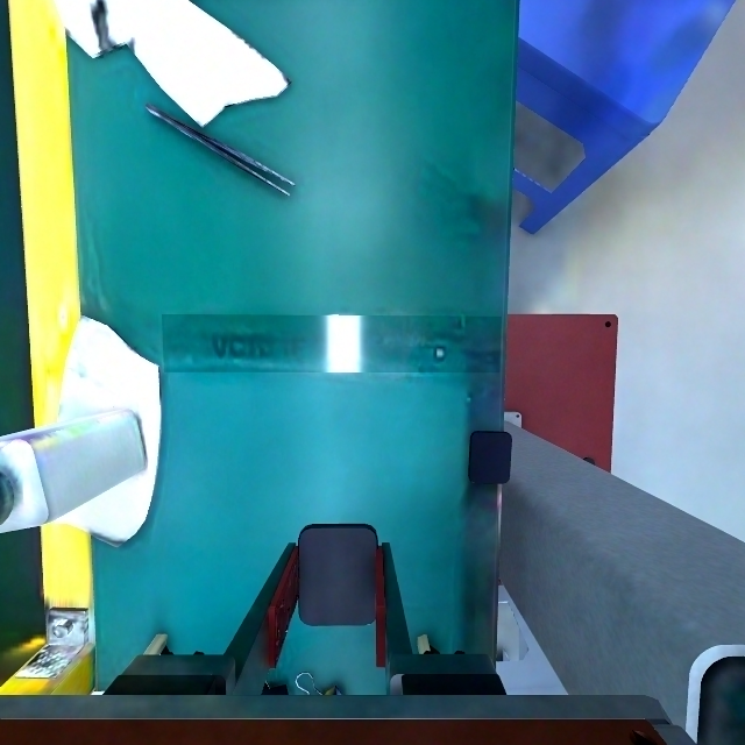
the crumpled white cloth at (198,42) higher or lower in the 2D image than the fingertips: Higher
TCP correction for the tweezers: Left: 126 millimeters and up: 273 millimeters
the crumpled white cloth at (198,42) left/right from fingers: Left: 116 millimeters
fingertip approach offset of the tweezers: 123 millimeters
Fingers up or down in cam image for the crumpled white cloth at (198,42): Up
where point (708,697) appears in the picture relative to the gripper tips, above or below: Below
